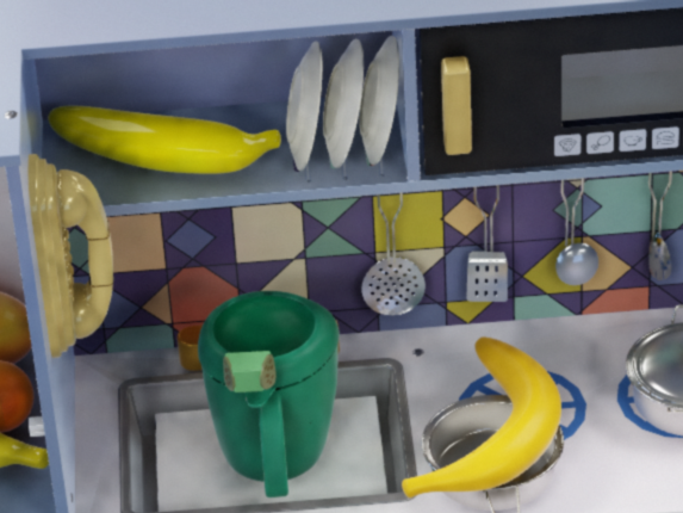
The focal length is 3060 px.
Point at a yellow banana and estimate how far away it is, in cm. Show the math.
Pixel: (179, 141)
Opposite edges: (53, 130), (261, 154)
Span in the image = sqrt((261 - 53)^2 + (154 - 130)^2) = 209 px
Physical span: about 15.1 cm
Distance = focal length * physical span / span in the image = 3060 * 15.1 / 209 = 221.1 cm
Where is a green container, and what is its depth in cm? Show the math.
Pixel: (277, 443)
Opposite edges: (217, 435), (331, 419)
Span in the image = sqrt((331 - 217)^2 + (435 - 419)^2) = 115 px
Physical span: about 8.3 cm
Distance = focal length * physical span / span in the image = 3060 * 8.3 / 115 = 220.9 cm
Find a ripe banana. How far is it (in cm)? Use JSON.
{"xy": [532, 388], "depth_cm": 216.3}
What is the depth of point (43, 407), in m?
2.056
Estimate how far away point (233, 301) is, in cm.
218.1
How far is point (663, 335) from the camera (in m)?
2.248
